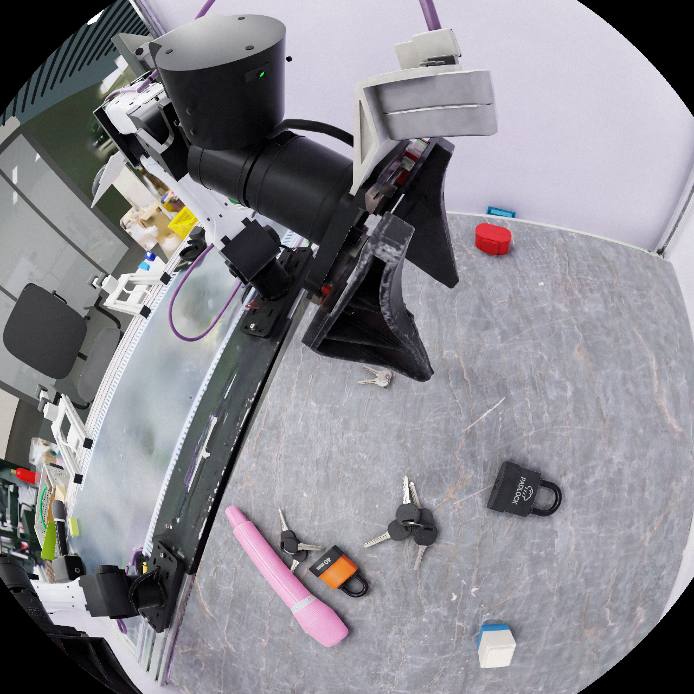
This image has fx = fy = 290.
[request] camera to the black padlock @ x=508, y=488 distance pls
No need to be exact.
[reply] 10in
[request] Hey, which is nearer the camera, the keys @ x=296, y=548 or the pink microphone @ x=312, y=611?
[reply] the pink microphone
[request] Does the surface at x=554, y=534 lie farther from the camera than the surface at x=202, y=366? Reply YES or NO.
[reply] NO
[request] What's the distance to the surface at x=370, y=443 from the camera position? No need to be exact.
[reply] 14in
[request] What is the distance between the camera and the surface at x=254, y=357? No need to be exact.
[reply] 19in
